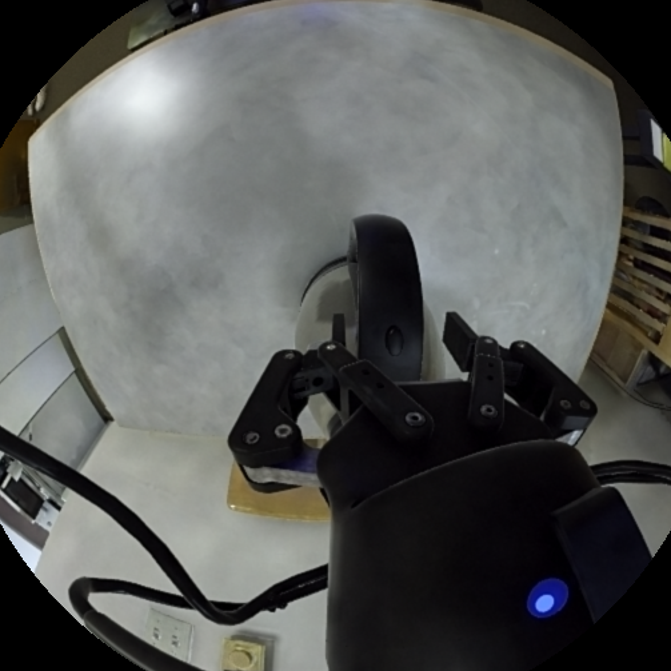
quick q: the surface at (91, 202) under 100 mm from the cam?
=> no
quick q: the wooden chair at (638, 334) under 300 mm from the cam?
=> no
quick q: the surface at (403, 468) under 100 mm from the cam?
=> yes
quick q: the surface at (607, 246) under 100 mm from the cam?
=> no
